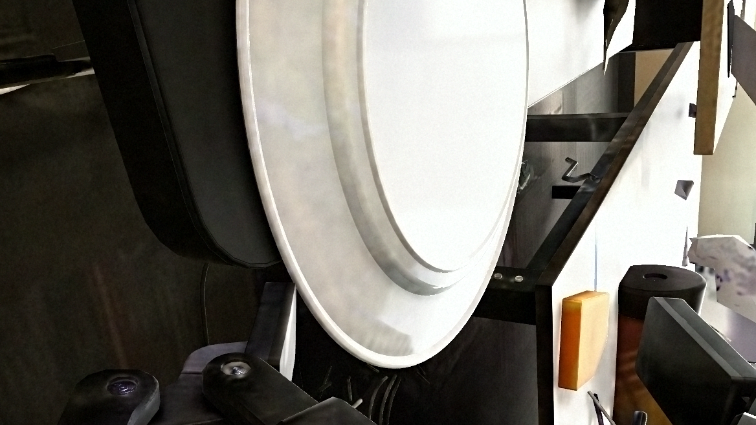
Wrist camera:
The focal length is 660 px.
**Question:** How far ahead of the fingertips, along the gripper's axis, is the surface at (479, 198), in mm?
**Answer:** about 61 millimeters

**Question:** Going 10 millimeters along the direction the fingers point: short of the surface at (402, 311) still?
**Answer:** yes

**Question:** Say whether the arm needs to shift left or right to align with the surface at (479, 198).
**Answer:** right

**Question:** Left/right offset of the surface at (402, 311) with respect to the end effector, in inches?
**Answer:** left 0.5 inches

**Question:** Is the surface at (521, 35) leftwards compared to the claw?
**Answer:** no

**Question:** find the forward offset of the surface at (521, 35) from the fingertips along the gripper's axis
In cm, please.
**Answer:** about 10.5 centimeters

